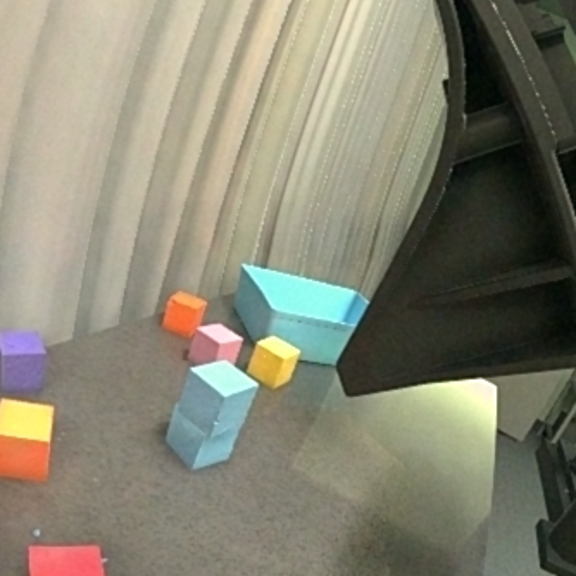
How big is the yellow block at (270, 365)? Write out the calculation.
Physical size ≈ 8.3 cm
Edge pixels: (262, 382), (283, 341)
Size in the image = sqrt((283 - 262)^2 + (382 - 341)^2) = 46 px
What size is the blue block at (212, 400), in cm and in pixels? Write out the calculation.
Physical size ≈ 8.4 cm
Edge pixels: (195, 425), (236, 368)
Size in the image = sqrt((236 - 195)^2 + (425 - 368)^2) = 70 px
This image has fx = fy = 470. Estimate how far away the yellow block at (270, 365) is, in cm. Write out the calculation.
Depth = focal length * physical size / size in the image = 470 * 8.3 / 46 = 84.8 cm
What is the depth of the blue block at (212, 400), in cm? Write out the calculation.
Depth = focal length * physical size / size in the image = 470 * 8.4 / 70 = 56.4 cm
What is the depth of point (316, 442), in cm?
70.7
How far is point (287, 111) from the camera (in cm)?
97.9
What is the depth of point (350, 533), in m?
0.544
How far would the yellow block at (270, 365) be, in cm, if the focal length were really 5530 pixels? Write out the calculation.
Depth = focal length * physical size / size in the image = 5530 * 8.3 / 46 = 997.8 cm
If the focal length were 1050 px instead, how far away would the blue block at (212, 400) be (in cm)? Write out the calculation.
Depth = focal length * physical size / size in the image = 1050 * 8.4 / 70 = 126.0 cm
